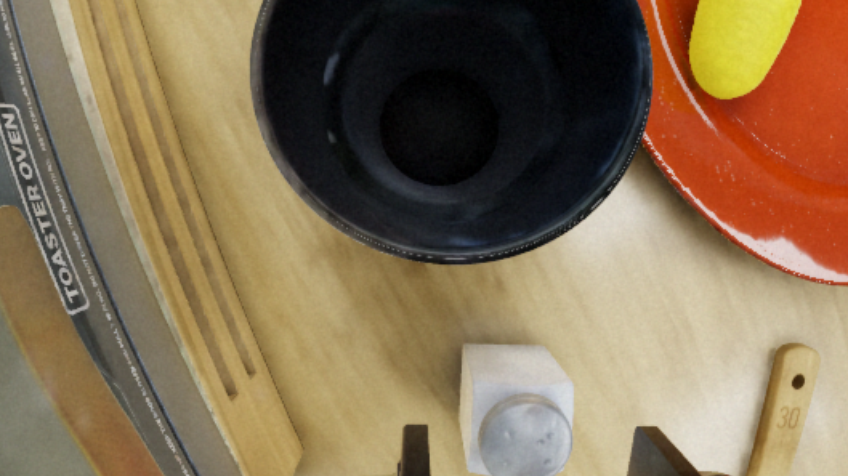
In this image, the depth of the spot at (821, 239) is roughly 21.7cm.
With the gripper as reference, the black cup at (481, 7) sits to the left.
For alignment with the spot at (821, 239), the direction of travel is right.
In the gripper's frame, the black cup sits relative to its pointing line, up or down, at 12.5cm up.
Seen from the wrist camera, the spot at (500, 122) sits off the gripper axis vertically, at 9.8cm up.
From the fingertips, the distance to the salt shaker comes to 1.8cm.
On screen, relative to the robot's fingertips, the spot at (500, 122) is higher.
